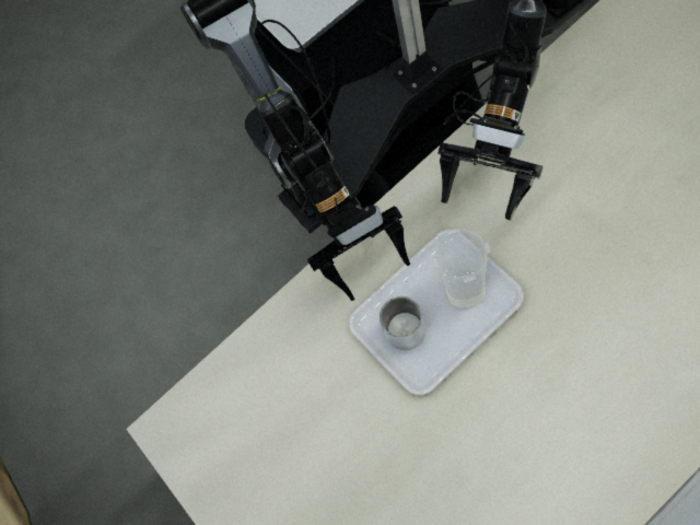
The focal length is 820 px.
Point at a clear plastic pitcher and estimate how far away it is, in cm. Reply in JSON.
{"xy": [468, 260], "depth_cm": 137.2}
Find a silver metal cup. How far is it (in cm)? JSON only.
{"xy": [410, 327], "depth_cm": 138.8}
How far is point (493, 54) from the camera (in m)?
1.547
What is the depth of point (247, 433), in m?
1.379
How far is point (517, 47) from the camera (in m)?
1.237
